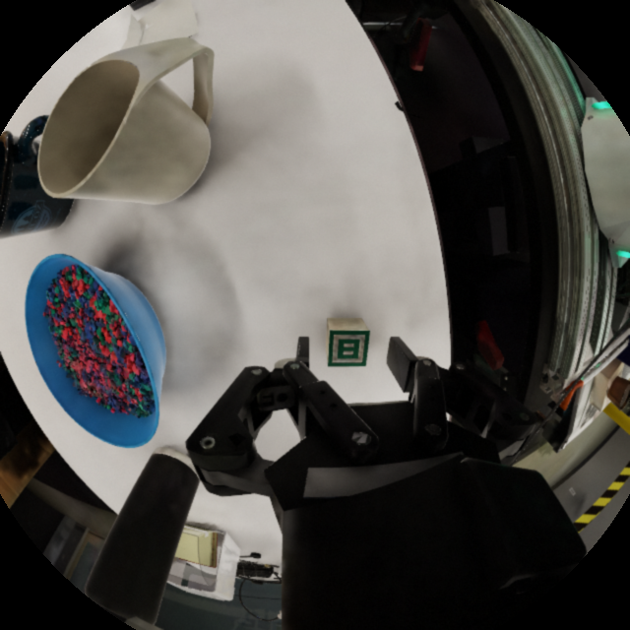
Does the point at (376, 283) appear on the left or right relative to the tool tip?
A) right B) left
A) right
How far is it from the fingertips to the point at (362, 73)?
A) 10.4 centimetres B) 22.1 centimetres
B) 22.1 centimetres
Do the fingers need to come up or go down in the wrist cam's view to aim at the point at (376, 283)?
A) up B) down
A) up
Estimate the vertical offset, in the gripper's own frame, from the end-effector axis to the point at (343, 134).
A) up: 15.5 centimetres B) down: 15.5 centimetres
A) up: 15.5 centimetres
